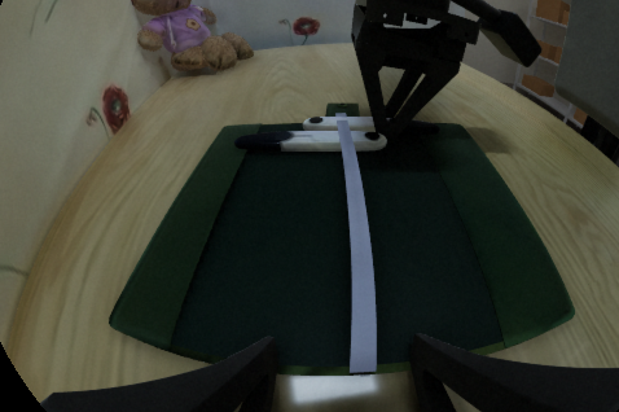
1. am I lined up on the dark green cover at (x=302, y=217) to within 30 mm
Write 1 for yes and 0 for no.
0
2. Please give the horizontal and the vertical move that line up the jaws with the spot at (x=144, y=160). Give it in mm.
left: 173; up: 75
3. What's the distance from the claw tips to the spot at (x=316, y=161)? Give it in mm. Just the number.
125
4. Does the TCP fall short of the dark green cover after 33 mm along its heading? Write 1 for yes and 0 for no.
1
